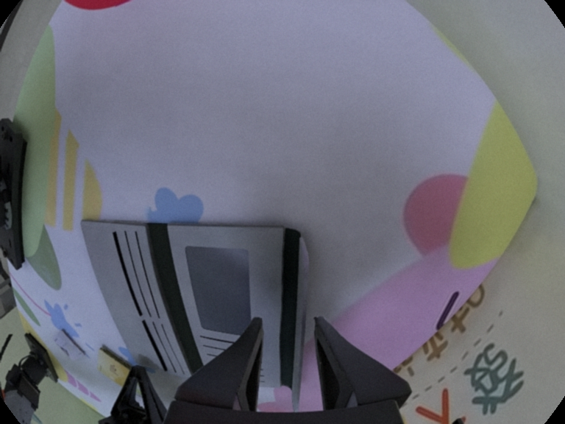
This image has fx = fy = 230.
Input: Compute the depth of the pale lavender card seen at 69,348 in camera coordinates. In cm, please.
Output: 22.0 centimeters.
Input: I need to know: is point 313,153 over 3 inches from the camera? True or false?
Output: True.
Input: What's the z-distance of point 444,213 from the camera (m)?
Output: 0.151 meters.
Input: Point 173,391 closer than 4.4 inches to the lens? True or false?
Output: False.
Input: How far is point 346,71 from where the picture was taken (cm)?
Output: 12.5 centimeters.
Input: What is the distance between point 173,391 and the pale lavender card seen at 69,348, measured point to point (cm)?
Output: 20.4 centimeters.
